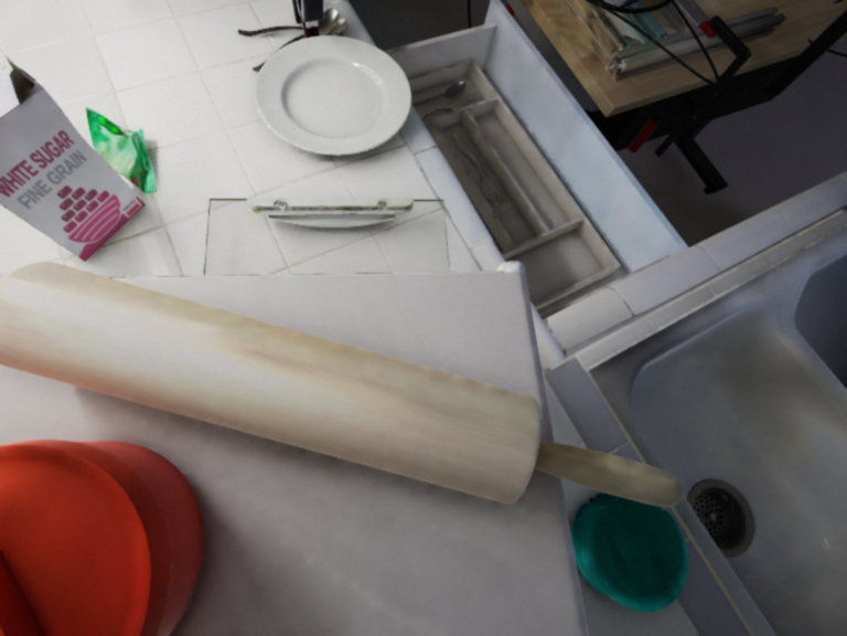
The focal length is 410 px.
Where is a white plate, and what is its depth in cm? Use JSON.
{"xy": [295, 99], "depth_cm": 56.6}
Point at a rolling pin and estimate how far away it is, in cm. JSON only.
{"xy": [425, 440], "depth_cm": 19.3}
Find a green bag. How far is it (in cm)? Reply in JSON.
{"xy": [133, 152], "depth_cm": 49.6}
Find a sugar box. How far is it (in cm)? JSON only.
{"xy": [40, 142], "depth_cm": 36.3}
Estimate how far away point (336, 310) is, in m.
0.267
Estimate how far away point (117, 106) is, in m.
0.541
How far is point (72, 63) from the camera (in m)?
0.556
